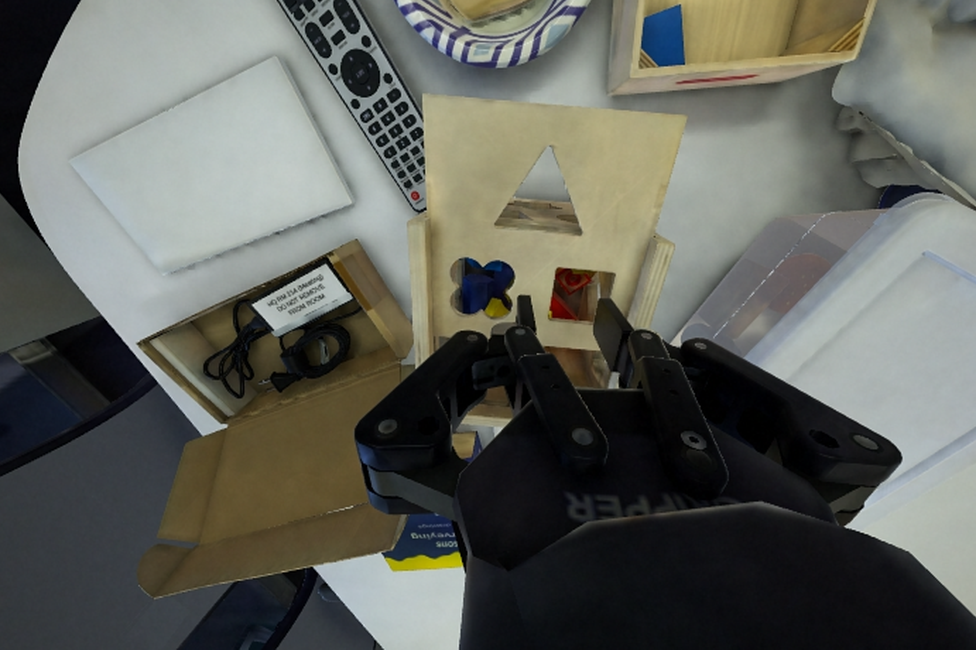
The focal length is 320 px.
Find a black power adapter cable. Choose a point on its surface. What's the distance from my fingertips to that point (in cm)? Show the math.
Where the fingertips would meet: at (563, 311), depth: about 17.0 cm
Black power adapter cable: at (290, 355), depth: about 34.8 cm
Forward = object depth - fingertip depth = 34.8 - 17.0 = 17.8 cm
Right of the fingertips: about -26.7 cm
Down from the fingertips: about 4.9 cm
Distance = sqrt(forward^2 + right^2 + down^2) = sqrt(17.8^2 + (-26.7)^2 + 4.9^2) = 32.5 cm
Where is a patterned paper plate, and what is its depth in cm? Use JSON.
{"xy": [432, 2], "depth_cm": 22.1}
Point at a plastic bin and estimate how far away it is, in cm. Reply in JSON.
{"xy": [784, 270], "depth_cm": 24.1}
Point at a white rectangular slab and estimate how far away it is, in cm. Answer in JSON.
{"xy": [181, 195], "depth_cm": 29.7}
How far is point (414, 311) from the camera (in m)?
0.186
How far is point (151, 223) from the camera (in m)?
0.310
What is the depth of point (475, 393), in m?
0.124
